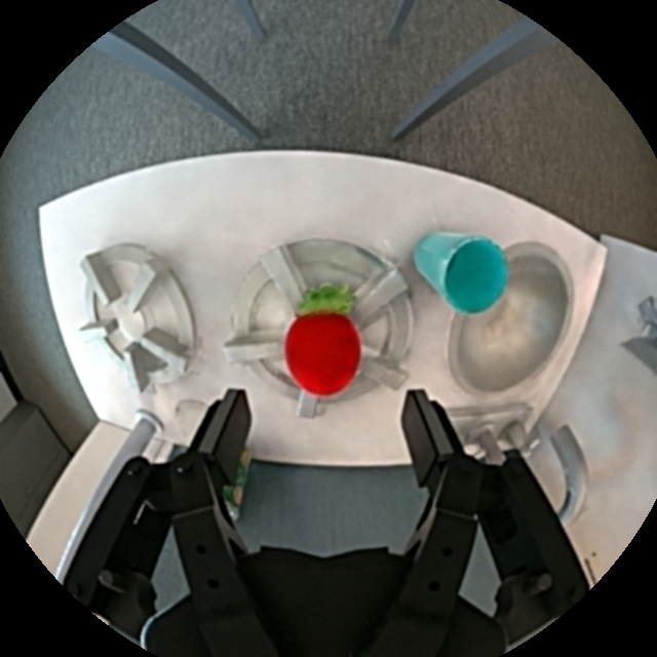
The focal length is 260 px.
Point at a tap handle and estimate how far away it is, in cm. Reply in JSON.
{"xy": [515, 432], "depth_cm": 21.8}
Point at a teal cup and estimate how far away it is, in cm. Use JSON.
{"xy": [472, 287], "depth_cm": 13.4}
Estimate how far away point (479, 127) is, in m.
0.467
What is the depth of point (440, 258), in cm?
11.3
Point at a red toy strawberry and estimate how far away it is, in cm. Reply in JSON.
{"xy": [329, 351], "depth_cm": 13.3}
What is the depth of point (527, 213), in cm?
14.1
